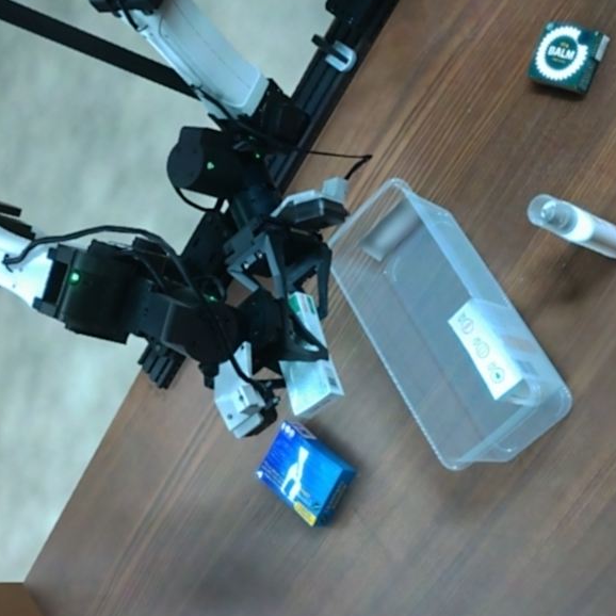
Looking at this photo, what's the depth of the blue box at (318, 491)? -> 1.39 m
So how far away from us is point (516, 276) in this picture? -> 1.30 m
Estimate, in the real 3D scene, the distance from point (62, 291) to the clear plastic container at (411, 263). -> 0.48 m
What depth would a depth sensor at the camera report for the white bottle at (613, 237)? -> 1.18 m
What's the depth of point (70, 204) in this frame? -> 3.07 m
Please report the distance between the lens and the small dark green box at (564, 55). -> 1.28 m
Depth reading at the clear plastic container at (411, 263)? -> 1.39 m
